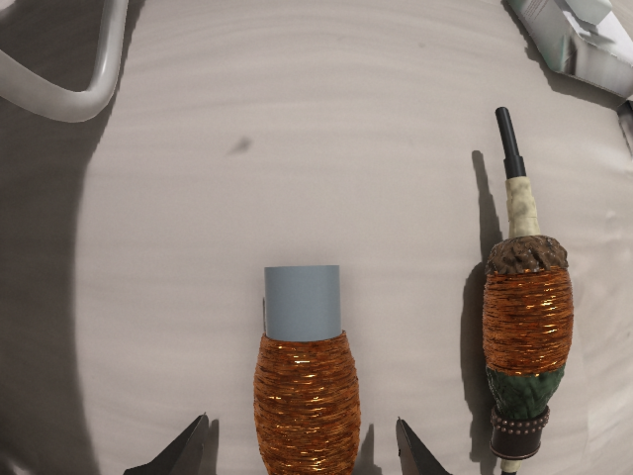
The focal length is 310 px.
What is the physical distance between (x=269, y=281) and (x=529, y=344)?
9.0cm

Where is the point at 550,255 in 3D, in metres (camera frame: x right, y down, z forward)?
(0.080, 0.006, 0.084)

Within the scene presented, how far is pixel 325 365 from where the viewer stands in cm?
8.3

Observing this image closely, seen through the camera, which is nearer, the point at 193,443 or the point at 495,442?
the point at 193,443

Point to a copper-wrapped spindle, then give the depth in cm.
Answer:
[526,279], 8.7 cm

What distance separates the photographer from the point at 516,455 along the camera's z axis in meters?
0.082

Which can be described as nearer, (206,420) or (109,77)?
(206,420)

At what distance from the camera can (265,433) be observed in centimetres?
8.1

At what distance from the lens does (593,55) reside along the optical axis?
0.109 m

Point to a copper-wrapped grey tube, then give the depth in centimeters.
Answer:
(293,432), 7.7 centimeters

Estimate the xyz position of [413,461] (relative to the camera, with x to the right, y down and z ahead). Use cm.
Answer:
(2.6, 6.0, 6.4)

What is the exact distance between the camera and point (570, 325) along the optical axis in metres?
0.080

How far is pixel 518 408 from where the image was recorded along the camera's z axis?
0.085m

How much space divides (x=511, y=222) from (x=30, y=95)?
203 mm

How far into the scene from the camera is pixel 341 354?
88 mm

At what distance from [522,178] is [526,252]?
0.031 m

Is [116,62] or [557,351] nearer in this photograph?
[557,351]

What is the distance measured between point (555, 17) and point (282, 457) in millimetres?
262

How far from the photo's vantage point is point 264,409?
0.082m
